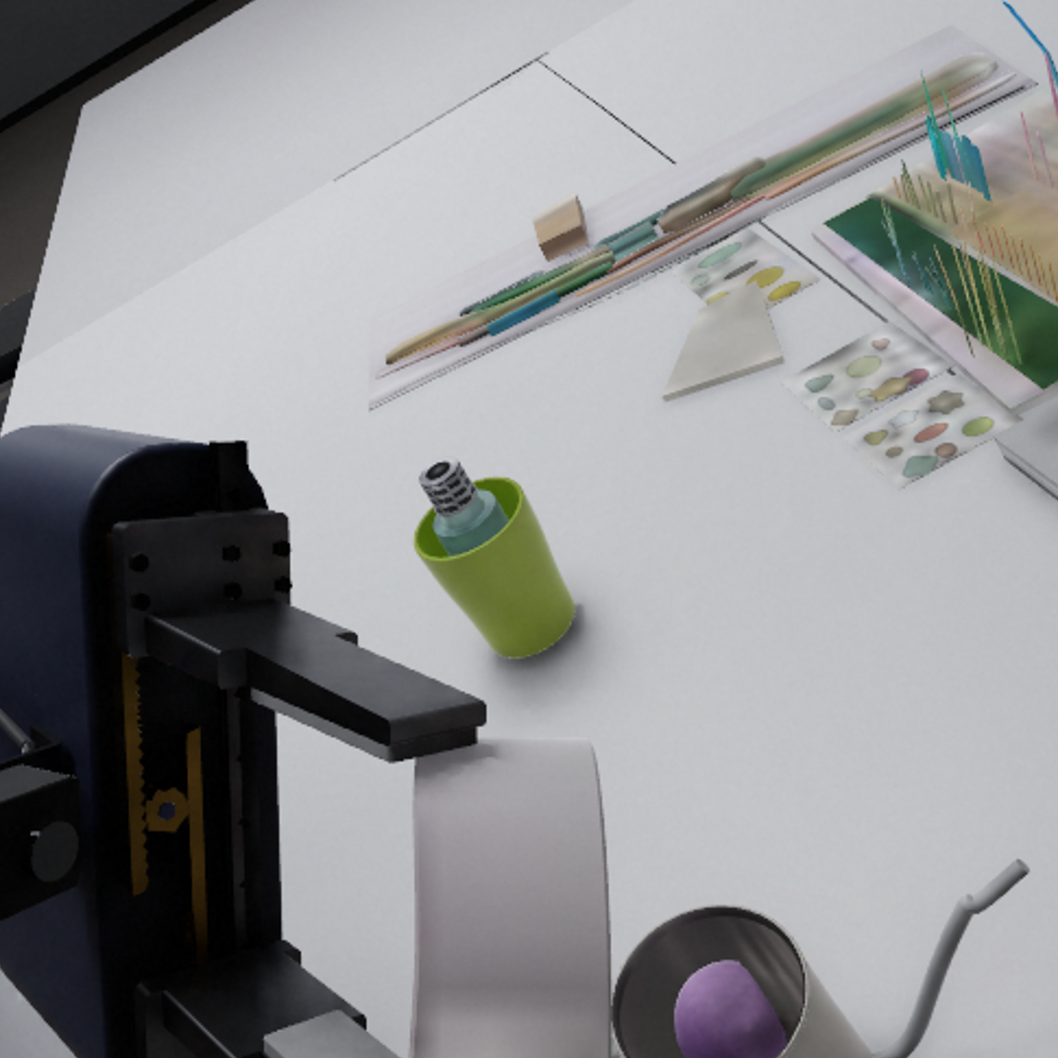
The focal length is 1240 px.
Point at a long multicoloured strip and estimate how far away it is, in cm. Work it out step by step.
Pixel: (668, 206)
Edge pixels: (368, 369), (994, 54)
Apparent size = √((994 − 368)² + (369 − 54)²) = 701 px
True size ≈ 59.2 cm
Depth = focal length × true size / apparent size = 1240 × 59.2 / 701 = 104.7 cm
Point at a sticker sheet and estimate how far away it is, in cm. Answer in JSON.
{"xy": [703, 275], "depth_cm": 99.5}
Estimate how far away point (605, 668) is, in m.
0.709
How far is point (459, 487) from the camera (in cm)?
69.6
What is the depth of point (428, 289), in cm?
124.6
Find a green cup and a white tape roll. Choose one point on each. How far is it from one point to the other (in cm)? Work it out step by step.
Green cup: pixel (520, 605), depth ≈ 72.0 cm
White tape roll: pixel (542, 958), depth ≈ 17.8 cm
Offset in the image plane ≈ 3.4 cm
Depth offset = 72.0 − 17.8 = 54.2 cm
Total distance = √(offset in the image plane² + depth offset²) = √(3.4² + 54.2²) = 54.3 cm
